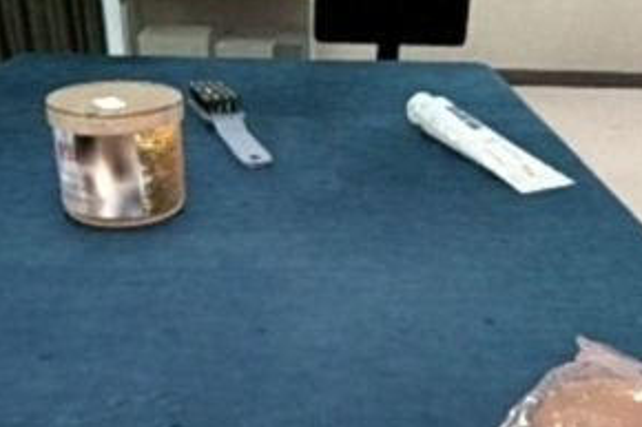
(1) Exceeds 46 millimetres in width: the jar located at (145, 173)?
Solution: yes
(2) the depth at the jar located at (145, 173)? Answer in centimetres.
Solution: about 47.6 centimetres
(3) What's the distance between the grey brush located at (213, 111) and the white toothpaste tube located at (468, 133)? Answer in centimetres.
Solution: about 23.7 centimetres
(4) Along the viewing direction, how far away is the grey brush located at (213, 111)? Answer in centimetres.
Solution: about 70.6 centimetres
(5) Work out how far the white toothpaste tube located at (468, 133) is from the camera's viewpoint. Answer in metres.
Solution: about 0.639 metres
